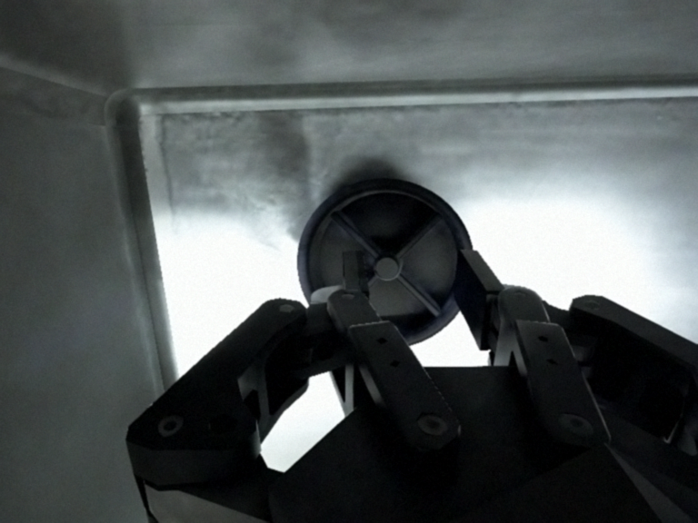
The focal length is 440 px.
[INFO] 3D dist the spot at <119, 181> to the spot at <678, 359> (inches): 8.4
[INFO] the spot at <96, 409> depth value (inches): 6.8
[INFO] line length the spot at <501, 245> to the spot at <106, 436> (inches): 8.0
